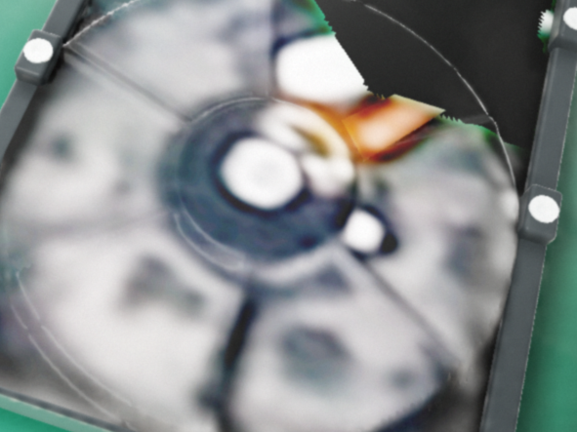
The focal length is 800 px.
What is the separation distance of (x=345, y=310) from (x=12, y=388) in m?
0.06

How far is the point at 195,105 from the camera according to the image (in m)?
0.15

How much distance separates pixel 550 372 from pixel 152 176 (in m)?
0.09

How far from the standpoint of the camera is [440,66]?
15.9 centimetres

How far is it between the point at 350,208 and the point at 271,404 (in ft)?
0.12

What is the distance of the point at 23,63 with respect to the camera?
14.2 cm

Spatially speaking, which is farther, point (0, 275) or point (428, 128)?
point (428, 128)

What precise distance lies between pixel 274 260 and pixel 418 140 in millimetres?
37

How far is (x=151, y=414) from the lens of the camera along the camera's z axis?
0.401 ft

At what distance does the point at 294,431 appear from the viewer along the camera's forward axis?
0.408ft

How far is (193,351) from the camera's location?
12.7 cm

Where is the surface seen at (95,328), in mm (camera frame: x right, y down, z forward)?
(-31, 18, 127)

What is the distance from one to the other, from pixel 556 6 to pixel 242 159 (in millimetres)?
78

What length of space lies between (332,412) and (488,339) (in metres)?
0.03

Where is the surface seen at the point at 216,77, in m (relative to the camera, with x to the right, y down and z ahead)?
(-0.014, -0.026, 0.151)

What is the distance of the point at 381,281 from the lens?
137mm

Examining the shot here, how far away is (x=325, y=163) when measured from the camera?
143mm

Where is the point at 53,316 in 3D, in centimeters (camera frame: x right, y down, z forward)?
(-3.8, 1.6, 12.6)

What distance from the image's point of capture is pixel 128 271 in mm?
132
